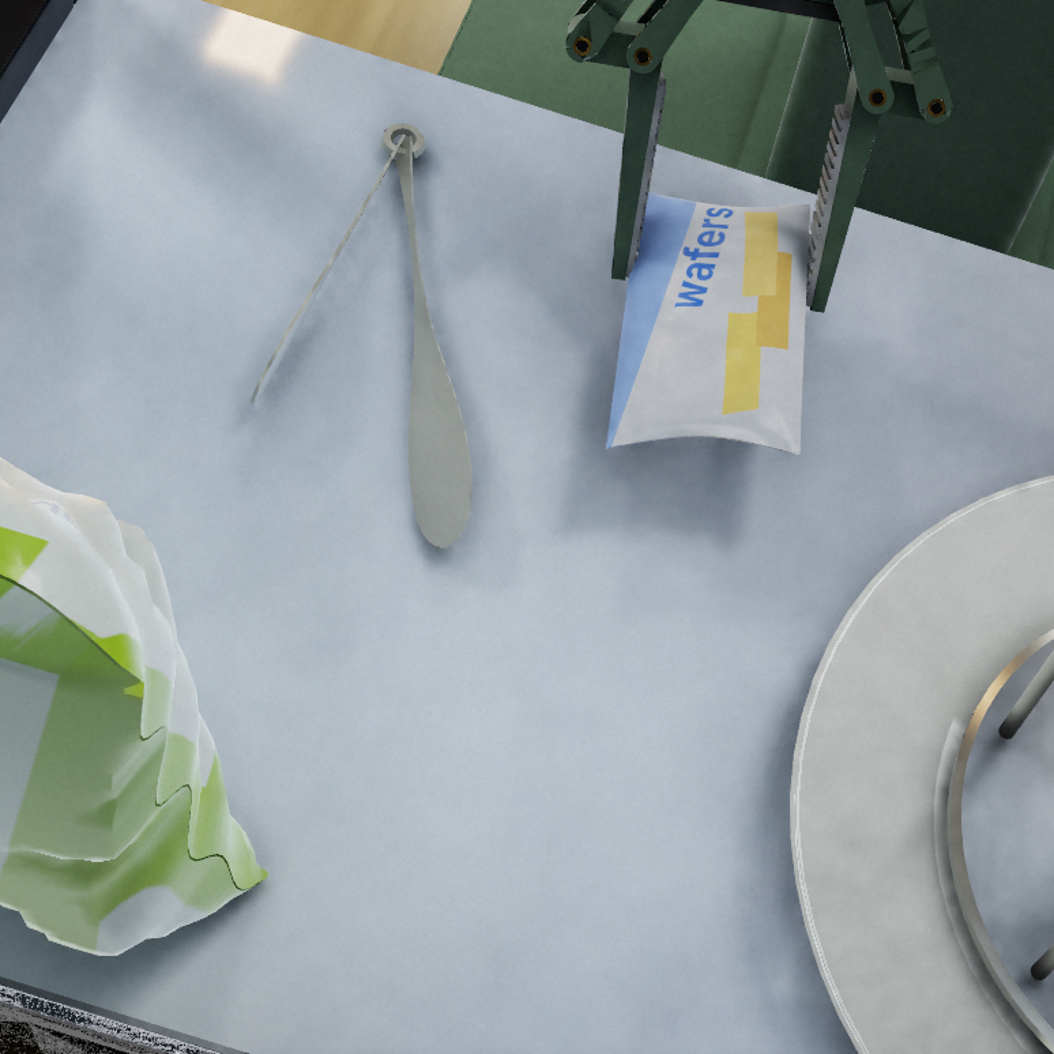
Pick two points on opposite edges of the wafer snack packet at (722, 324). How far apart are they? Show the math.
Actual size ≈ 6.2 cm
Opposite edges: (623, 320), (804, 328)
Apparent size = sqrt((804 - 623)^2 + (328 - 320)^2) = 181 px
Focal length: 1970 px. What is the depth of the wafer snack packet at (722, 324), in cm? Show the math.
Distance = focal length * actual size / apparent size = 1970 * 6.2 / 181 = 67.5 cm
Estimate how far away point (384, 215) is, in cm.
71.0
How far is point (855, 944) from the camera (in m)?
0.573
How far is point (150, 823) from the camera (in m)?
0.455
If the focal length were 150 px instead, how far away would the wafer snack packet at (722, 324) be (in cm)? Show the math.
Distance = focal length * actual size / apparent size = 150 * 6.2 / 181 = 5.1 cm
